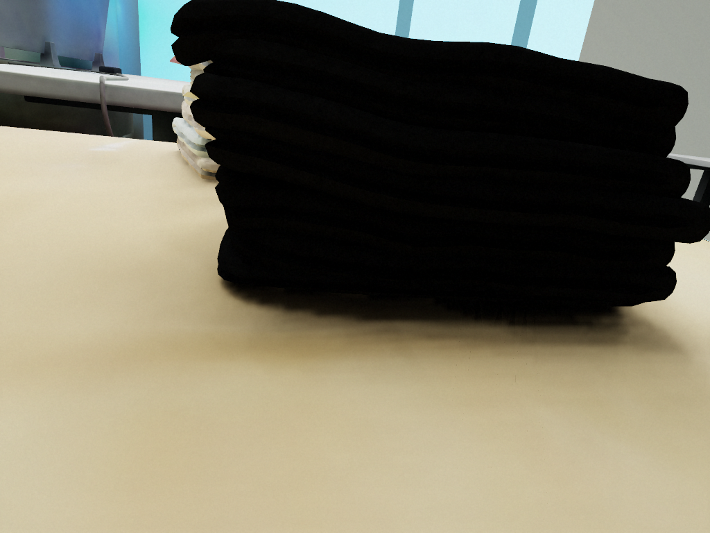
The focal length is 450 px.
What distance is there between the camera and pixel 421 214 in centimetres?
13.4

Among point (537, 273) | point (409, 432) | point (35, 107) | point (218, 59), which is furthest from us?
point (35, 107)

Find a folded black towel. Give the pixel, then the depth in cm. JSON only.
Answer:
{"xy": [439, 196], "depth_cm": 13.3}

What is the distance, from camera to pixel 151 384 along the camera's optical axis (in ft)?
0.337

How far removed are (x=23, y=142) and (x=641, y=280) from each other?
45.8 centimetres

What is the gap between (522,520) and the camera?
0.262ft

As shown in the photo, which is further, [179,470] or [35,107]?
[35,107]

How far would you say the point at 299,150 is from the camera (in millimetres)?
127

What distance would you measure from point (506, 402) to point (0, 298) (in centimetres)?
14.6

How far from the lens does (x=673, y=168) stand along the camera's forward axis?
14.4cm

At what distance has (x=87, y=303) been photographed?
13.4cm

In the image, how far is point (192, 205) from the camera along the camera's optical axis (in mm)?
255

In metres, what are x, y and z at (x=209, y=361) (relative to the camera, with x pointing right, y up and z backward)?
(-0.037, -0.024, -0.114)

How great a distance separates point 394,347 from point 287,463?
5.4 centimetres

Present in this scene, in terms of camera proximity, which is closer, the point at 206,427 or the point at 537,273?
the point at 206,427

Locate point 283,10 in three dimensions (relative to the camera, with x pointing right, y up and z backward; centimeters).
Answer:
(-1.9, 6.8, -11.8)

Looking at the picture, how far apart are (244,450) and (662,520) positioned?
8.0 cm

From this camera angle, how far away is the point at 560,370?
0.428 feet
